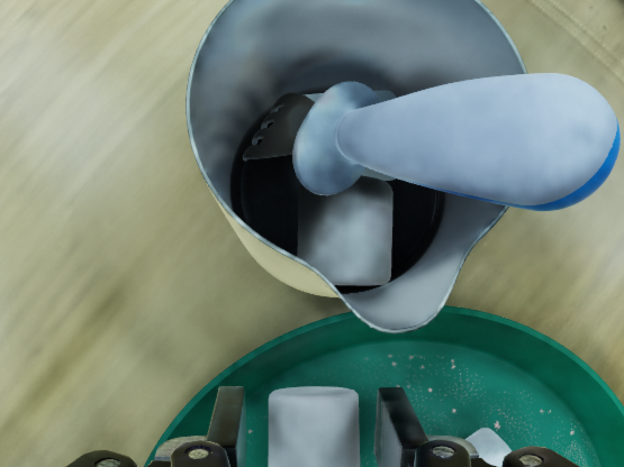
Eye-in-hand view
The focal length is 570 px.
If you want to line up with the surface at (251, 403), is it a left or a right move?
Going by the photo, left.
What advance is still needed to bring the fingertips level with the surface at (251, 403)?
Still 1.9 cm.
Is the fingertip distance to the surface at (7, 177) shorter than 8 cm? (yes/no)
no
